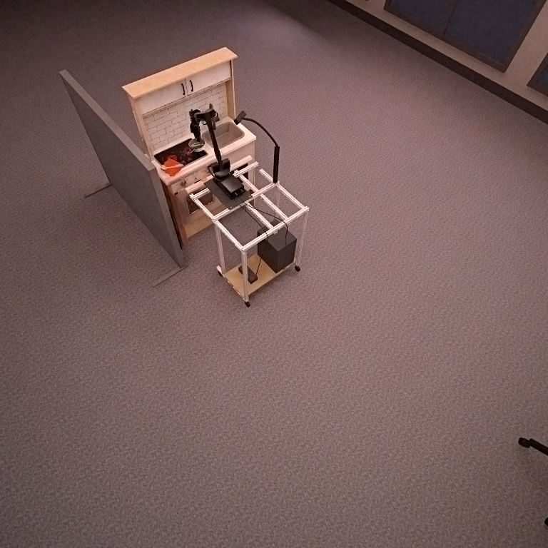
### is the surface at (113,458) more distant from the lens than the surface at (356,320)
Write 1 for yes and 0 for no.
0

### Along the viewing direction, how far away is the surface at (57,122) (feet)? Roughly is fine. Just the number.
11

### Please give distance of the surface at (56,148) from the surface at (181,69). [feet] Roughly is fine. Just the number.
6

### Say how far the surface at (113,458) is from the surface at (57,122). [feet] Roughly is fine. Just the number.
10

